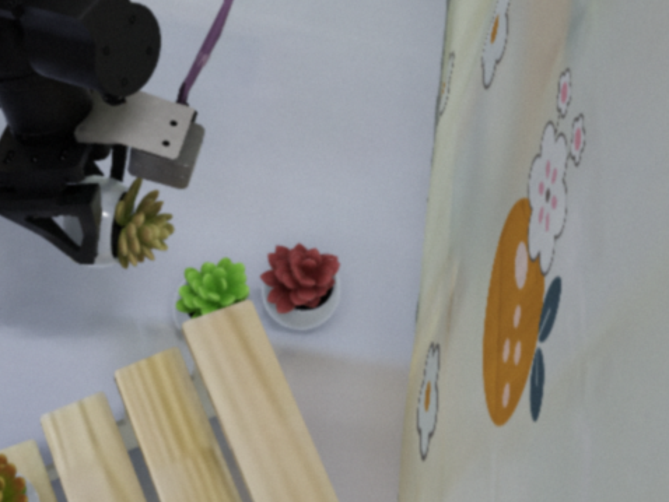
Question: From where this photo was taken, how far away is the red succulent at (307, 287)?
Answer: 113.8 cm.

Question: Please report the distance between the lens and the spot at (125, 436).
Answer: 108.2 cm.

Question: what is distance of the spot at (151, 27) to the camera
Answer: 84.6 cm.

Question: Work out how far the wooden tiered display shelf at (277, 439) is from the camera's viewpoint.
Answer: 95.5 cm.

